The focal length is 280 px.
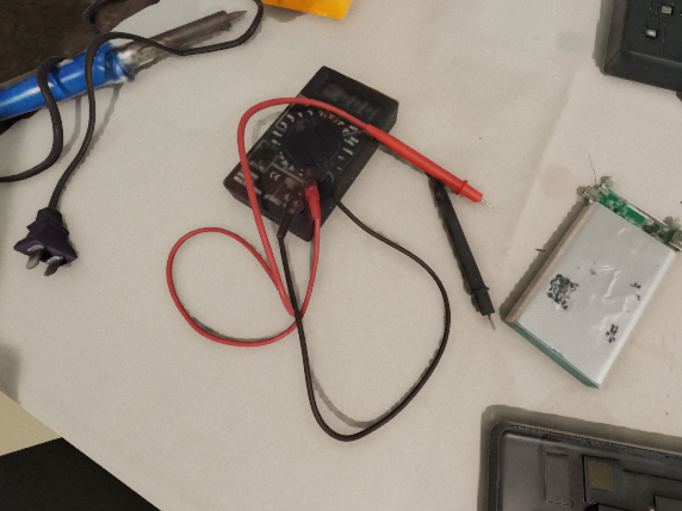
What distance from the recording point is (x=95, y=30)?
0.920 feet

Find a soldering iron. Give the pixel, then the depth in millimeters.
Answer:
(1, 95), 237 millimeters

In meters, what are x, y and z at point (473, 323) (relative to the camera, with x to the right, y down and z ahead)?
(0.088, 0.045, 0.174)

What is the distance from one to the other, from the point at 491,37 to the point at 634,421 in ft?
1.025

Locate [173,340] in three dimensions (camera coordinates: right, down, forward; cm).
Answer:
(-10.6, 5.5, 18.6)

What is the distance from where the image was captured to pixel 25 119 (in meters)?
0.254

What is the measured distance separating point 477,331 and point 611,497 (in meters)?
0.105

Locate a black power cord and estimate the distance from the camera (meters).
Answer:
[48,235], 0.202 meters

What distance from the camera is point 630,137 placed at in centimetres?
20.9

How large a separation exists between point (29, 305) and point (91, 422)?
0.093 m

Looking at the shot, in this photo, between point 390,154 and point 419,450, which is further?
point 390,154

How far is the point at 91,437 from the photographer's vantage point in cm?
17.1

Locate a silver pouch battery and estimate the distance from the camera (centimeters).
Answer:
(599, 290), 16.3 centimeters

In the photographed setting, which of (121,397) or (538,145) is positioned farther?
(538,145)

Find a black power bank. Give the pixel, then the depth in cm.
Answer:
(663,50), 20.5 cm

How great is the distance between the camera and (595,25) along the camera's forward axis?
0.247 meters

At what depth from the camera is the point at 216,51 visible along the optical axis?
0.266m

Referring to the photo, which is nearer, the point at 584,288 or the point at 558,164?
the point at 584,288

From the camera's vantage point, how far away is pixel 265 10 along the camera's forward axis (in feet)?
0.916

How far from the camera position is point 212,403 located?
17.2 centimetres

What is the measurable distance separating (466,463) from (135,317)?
0.737 ft
